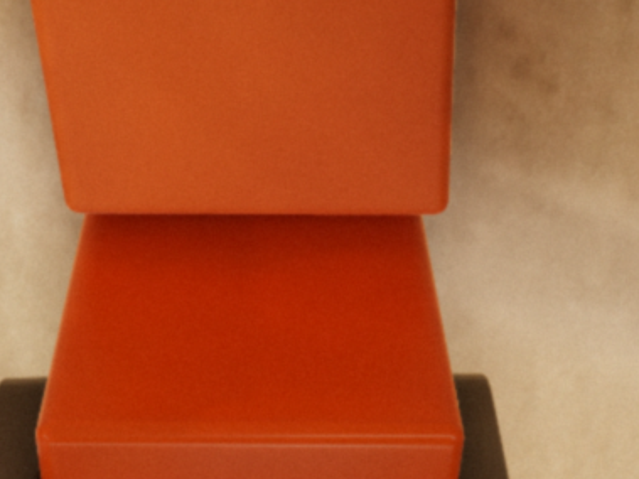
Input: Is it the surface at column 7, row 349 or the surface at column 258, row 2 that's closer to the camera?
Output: the surface at column 258, row 2
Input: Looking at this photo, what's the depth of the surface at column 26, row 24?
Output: ~10.0 centimeters
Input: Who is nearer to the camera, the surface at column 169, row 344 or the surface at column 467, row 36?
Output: the surface at column 169, row 344
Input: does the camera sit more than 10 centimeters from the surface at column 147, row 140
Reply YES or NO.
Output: NO
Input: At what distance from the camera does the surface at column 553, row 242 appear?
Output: ~11.5 centimeters
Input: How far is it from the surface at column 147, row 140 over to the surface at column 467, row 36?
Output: ~3.1 centimeters
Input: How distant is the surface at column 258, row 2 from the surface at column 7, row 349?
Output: ~5.4 centimeters
